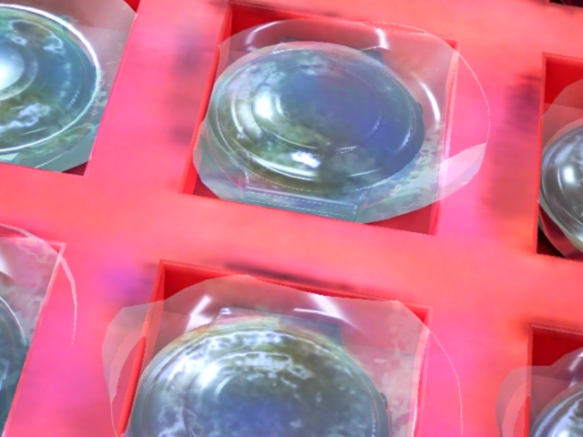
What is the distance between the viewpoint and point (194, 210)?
1.096 ft

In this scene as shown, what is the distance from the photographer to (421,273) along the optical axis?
328mm

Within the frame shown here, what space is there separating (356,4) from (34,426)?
0.138 meters

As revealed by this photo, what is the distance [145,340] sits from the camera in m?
0.311

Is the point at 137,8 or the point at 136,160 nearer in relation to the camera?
the point at 136,160

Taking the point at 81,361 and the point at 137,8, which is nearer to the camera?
the point at 81,361

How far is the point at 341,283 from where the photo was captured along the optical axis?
324 millimetres

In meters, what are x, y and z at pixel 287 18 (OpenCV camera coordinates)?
(-0.001, -0.045, 0.381)

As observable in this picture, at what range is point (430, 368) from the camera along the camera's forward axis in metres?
0.311

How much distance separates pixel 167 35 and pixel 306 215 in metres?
0.061

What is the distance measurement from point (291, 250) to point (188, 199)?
24 mm

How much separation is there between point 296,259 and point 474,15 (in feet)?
0.292

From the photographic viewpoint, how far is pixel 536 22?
1.264ft

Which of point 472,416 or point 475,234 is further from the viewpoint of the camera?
point 475,234

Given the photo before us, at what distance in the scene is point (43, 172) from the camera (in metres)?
0.338

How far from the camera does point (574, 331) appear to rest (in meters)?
0.321

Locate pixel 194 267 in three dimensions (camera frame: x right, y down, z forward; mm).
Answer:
(-19, 9, 324)

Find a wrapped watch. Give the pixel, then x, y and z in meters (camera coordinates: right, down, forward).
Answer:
(352, 359), at (0.011, 0.026, 0.314)
